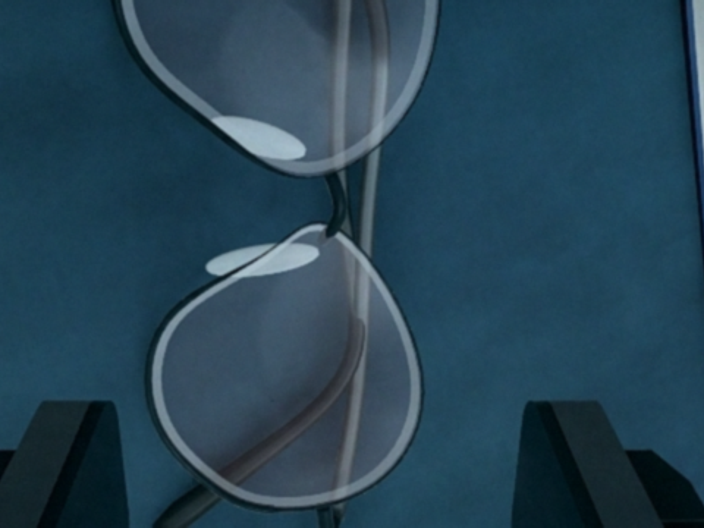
fingertip-to-pixel column 206, row 506 lateral offset: Left: 21 millimeters
fingertips → the glasses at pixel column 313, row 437: 62 millimeters
EE vertical move in image to aim at pixel column 206, row 506: Down
fingertips to pixel column 206, row 506 along approach axis: 57 millimeters
